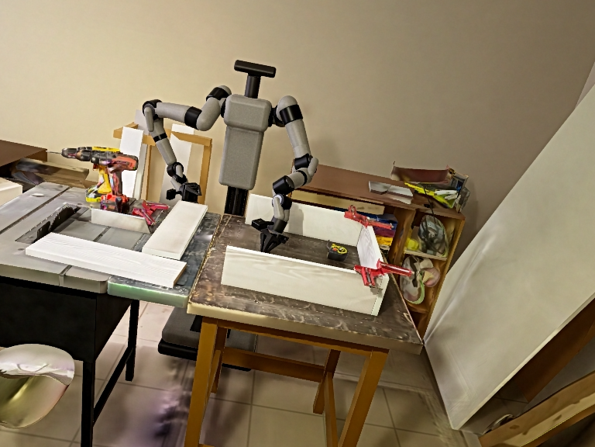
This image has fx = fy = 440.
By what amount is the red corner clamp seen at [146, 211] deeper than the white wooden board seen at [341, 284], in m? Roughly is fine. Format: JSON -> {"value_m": 0.3}
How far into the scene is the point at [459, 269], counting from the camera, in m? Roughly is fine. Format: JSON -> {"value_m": 2.9}
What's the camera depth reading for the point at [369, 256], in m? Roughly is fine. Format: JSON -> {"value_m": 1.6}
